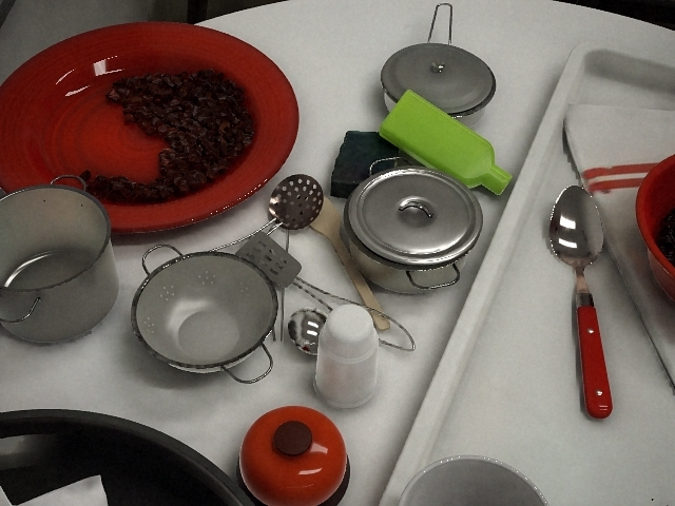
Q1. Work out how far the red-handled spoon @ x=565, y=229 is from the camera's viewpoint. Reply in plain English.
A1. Measured from the camera, the red-handled spoon @ x=565, y=229 is 69.9 centimeters away.

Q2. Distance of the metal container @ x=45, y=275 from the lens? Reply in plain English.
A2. The metal container @ x=45, y=275 lies at roughly 66.9 centimeters from the camera.

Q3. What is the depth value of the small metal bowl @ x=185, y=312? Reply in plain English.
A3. From the lens, the small metal bowl @ x=185, y=312 is about 64.2 centimeters away.

